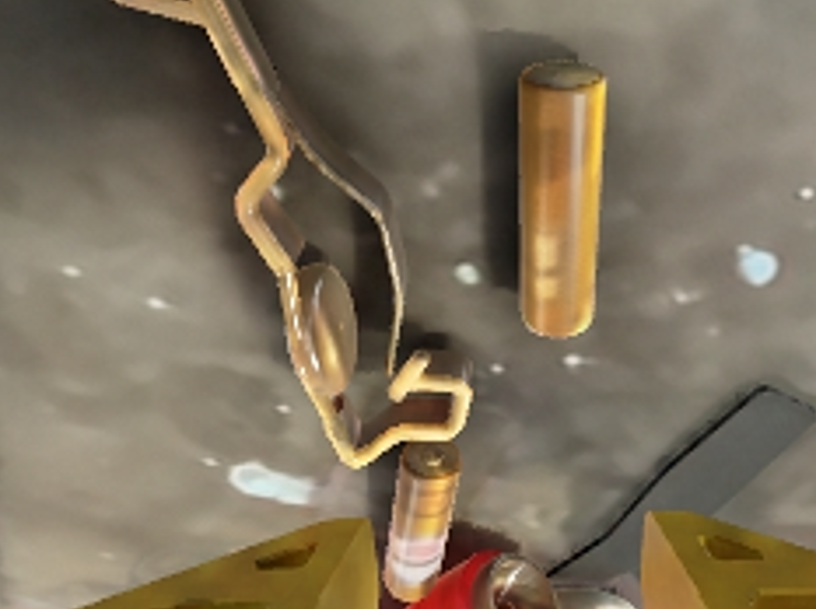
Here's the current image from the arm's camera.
the single gold battery at (558,299) camera range (inches) = 5
the single gold battery at (558,299) measured length (inches) = 2
